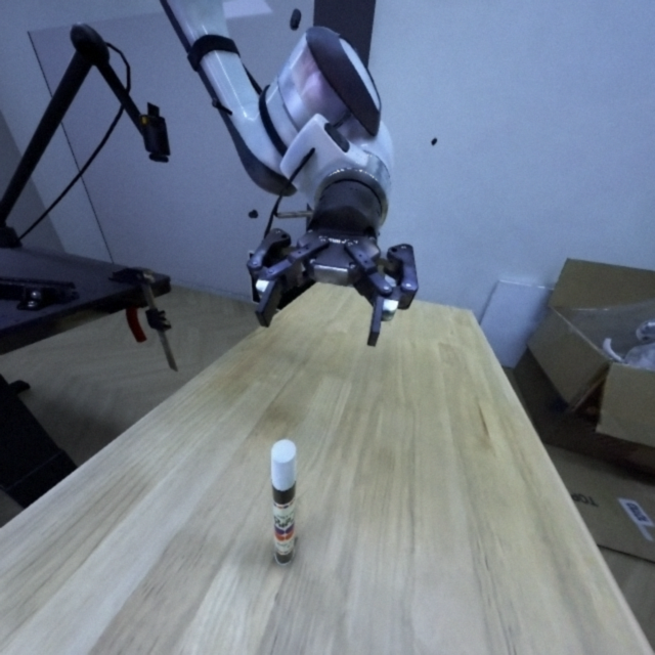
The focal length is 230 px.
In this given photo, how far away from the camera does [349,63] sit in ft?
0.737

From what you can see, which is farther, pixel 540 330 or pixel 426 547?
pixel 540 330

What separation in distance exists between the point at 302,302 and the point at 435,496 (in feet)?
1.710

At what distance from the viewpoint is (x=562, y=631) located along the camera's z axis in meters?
0.174

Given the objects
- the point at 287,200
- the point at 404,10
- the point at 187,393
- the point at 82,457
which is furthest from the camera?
the point at 287,200

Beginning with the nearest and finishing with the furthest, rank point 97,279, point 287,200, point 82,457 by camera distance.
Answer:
point 97,279 < point 82,457 < point 287,200

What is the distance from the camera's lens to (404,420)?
1.092 feet

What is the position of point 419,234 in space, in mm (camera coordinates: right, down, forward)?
(606, -612, 1530)

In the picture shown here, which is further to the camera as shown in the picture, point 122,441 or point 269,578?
point 122,441

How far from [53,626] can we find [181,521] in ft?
0.262

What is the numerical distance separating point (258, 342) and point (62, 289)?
0.332 meters

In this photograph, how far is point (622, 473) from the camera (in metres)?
1.021

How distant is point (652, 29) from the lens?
936 mm

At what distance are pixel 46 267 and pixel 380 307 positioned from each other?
2.508ft

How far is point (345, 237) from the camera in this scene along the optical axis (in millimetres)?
229

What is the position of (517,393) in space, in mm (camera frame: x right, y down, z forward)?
(1165, 405, 1420)

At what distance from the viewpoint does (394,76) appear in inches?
48.90

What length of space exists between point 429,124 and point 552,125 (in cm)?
57.3

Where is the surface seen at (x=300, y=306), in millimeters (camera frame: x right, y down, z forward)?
(-75, -58, 638)

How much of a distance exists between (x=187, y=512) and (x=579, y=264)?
1.874m

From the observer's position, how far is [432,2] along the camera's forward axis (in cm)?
109.2

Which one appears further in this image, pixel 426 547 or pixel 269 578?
pixel 426 547

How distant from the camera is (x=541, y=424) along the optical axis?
45.95 inches
